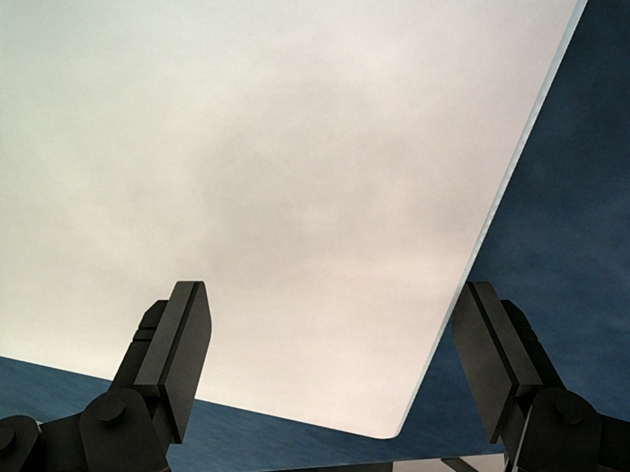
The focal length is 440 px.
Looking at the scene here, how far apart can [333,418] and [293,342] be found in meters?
0.06

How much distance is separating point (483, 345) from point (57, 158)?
0.390 feet

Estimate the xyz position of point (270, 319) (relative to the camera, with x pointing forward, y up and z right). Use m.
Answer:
(0.148, -0.028, -0.015)

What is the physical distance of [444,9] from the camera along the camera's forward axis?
7.2 cm

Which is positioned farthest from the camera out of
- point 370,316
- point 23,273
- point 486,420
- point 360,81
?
point 23,273

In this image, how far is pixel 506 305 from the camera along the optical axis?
0.12 metres

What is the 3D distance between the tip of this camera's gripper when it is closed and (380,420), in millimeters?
84

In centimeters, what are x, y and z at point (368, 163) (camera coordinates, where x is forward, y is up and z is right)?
(9.6, 1.6, 1.2)

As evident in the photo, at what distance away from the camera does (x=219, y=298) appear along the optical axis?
146 mm

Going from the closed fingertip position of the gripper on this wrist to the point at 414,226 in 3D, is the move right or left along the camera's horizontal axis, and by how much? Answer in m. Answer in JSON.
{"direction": "right", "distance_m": 0.019}

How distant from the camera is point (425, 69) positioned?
0.08 m

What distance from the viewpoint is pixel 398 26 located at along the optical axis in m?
0.08

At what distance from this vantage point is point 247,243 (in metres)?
0.12

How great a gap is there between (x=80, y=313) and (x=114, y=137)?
97 mm

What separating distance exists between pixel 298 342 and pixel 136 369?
64mm

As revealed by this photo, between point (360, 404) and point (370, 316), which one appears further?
point (360, 404)

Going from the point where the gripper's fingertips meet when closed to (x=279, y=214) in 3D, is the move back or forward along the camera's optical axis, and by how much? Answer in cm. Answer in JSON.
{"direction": "back", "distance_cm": 1.8}

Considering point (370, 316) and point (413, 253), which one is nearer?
point (413, 253)

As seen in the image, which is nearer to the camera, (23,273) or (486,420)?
(486,420)

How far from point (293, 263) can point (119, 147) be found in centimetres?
5.4

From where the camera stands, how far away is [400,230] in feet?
0.36

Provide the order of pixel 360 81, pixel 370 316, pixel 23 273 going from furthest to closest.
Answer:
pixel 23 273 > pixel 370 316 > pixel 360 81

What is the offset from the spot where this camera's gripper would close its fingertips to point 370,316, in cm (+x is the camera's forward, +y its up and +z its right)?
(0.5, -0.6, 1.2)

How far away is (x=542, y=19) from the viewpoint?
71 millimetres

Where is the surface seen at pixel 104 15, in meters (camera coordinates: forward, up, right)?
(0.085, 0.043, -0.041)

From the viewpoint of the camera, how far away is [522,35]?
0.240ft

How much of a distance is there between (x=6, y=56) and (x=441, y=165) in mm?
97
